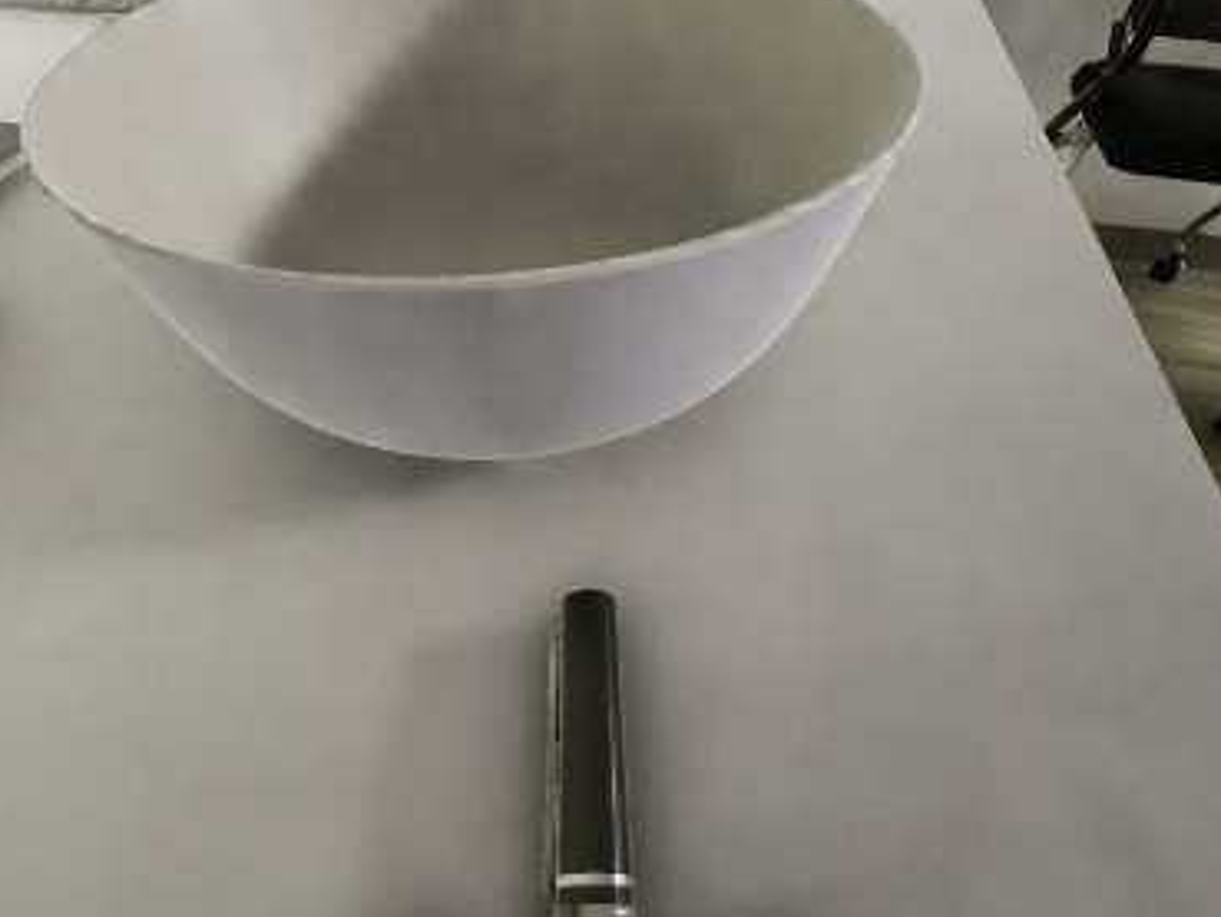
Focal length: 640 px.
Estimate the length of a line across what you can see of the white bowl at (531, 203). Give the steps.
Physical size ≈ 13.5 cm
Edges: (43, 195), (873, 195)
Size in pixels = 873 − 43 = 830 px
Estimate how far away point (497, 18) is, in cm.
19.9
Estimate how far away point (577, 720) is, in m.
0.10
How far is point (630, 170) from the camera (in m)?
0.21
